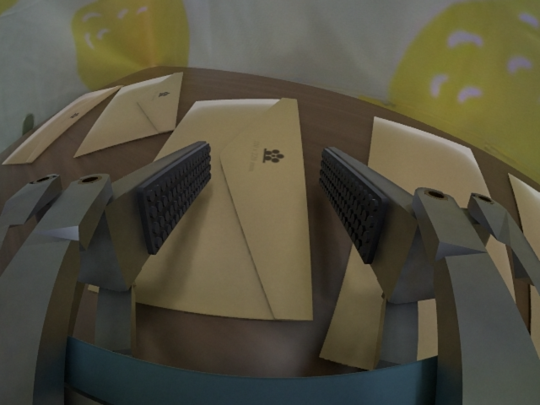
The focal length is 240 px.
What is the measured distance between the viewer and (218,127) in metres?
0.192

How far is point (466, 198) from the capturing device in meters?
0.132

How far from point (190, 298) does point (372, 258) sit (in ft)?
0.241

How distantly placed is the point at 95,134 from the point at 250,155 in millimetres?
178

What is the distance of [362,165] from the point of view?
8.6cm

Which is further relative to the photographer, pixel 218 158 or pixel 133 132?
pixel 133 132

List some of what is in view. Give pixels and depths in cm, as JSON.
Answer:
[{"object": "tan envelope", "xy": [79, 109], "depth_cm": 26.6}]

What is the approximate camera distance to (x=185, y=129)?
19.3 cm

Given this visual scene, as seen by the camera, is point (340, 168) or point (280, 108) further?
point (280, 108)

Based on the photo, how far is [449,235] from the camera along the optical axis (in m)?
0.028

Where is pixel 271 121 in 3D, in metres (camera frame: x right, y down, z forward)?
(0.001, -0.068, 0.195)

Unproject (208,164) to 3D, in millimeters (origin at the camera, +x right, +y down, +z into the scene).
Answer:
(-32, -20, 124)

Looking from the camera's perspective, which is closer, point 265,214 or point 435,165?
point 265,214

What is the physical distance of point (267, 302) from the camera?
0.093m

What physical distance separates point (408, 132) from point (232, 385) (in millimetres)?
234

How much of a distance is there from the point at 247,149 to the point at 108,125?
0.569 ft

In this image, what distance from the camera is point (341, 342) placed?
79mm

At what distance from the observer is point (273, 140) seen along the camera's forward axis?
6.85 inches
